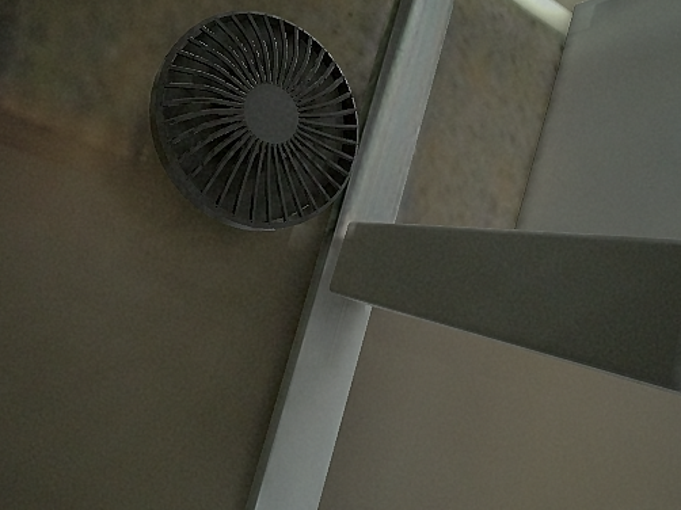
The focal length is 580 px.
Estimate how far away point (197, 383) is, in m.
0.581
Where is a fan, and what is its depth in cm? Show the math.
Position in the image: (229, 77)
Endpoints: (253, 10), (253, 230)
Apparent span = 230 - 10 = 220 px
True span ≈ 20.9 cm
Distance = focal length · true span / apparent span = 580 · 20.9 / 220 = 55.1 cm
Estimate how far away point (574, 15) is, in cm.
81.2
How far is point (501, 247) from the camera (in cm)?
42.0
